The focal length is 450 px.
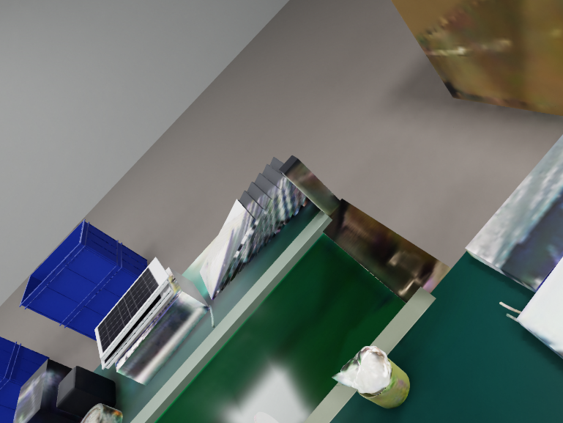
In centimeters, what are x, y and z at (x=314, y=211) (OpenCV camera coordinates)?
(9.4, 0.1, 120.5)

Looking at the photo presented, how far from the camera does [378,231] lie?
3.238 feet

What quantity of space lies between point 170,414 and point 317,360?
45.8cm

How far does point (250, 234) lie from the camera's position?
1.26 meters

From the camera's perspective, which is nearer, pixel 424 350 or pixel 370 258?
pixel 424 350

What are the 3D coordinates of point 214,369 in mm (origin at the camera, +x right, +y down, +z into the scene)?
(-155, 381, 1121)

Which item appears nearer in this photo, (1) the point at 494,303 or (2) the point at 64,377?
(1) the point at 494,303

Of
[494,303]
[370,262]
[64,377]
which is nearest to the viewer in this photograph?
[494,303]

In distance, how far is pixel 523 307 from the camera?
0.62 metres

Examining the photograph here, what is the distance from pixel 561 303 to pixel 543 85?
1491mm

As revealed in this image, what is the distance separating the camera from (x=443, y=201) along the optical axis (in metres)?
1.97

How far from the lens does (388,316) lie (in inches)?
32.42

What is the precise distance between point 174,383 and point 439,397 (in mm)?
742

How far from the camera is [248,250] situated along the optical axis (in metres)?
1.28

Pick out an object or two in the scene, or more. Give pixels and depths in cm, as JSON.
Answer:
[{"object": "yellowish cup", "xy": [398, 388], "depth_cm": 65.7}]

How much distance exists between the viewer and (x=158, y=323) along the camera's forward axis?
122.9cm

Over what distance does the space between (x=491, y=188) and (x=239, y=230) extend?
3.715 ft

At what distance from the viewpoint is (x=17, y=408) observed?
132.4 centimetres
